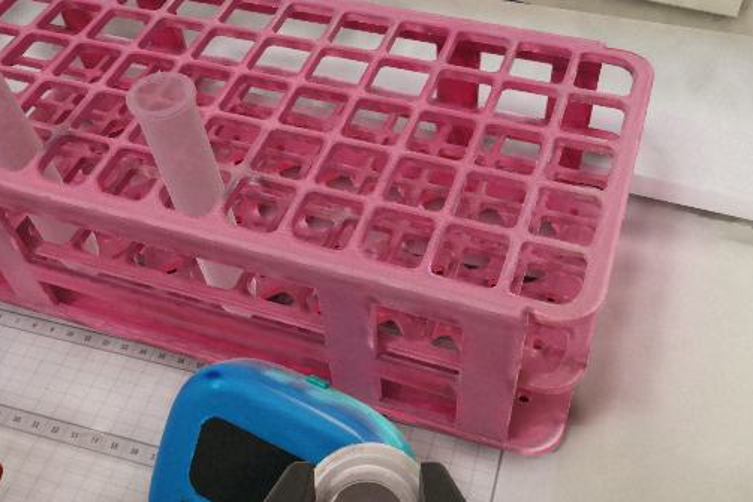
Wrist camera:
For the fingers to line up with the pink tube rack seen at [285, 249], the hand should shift 2.3 cm left.
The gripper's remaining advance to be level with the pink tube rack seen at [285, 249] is 9.2 cm.
